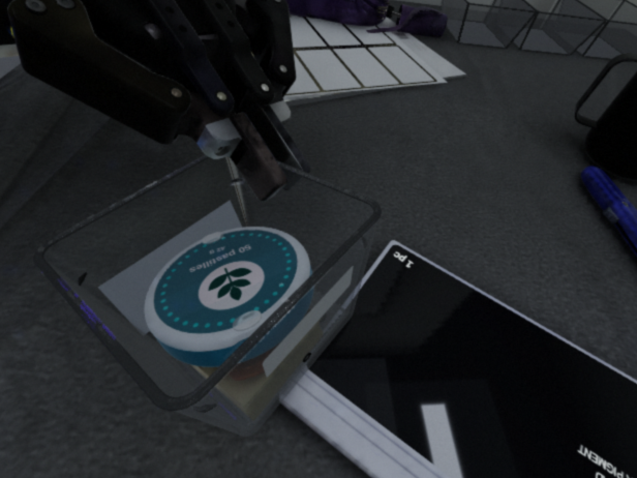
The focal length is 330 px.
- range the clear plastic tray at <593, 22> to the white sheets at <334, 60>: 39.3 cm.
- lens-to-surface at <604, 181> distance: 29.1 cm.
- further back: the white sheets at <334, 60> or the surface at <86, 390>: The white sheets at <334, 60>.
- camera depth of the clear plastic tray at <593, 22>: 46.4 cm.
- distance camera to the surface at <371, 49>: 44.1 cm.
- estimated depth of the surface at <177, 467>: 15.3 cm.
